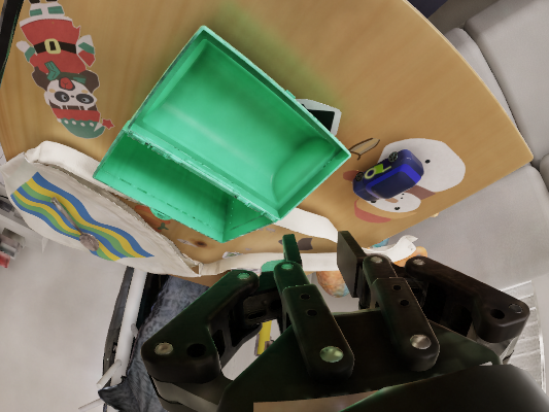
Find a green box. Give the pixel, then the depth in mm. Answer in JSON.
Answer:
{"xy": [216, 162], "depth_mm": 216}

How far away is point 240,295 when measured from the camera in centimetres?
10.8

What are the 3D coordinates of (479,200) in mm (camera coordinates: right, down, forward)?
(775, -32, 975)

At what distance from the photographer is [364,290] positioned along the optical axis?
0.126 m

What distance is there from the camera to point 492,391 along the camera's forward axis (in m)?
0.031

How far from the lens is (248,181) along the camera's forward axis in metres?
0.234

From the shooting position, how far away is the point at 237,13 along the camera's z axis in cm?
16.0

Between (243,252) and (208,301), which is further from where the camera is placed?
(243,252)

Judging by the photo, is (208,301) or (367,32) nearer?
(208,301)

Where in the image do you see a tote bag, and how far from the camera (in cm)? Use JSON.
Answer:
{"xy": [97, 205], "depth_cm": 35.7}

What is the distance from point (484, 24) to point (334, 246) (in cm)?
73.4

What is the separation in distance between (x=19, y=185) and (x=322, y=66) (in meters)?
0.426

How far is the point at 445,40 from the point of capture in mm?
155

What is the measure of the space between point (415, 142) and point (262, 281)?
18.6 cm

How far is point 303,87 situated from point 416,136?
4.01 inches

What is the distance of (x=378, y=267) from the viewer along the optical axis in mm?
118

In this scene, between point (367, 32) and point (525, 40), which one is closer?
point (367, 32)

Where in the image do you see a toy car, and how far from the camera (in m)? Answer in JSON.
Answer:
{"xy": [404, 164], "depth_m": 0.233}

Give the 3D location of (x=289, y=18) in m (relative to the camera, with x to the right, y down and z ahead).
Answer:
(0.011, -0.114, 0.161)

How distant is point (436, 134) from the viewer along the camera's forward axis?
22.2cm
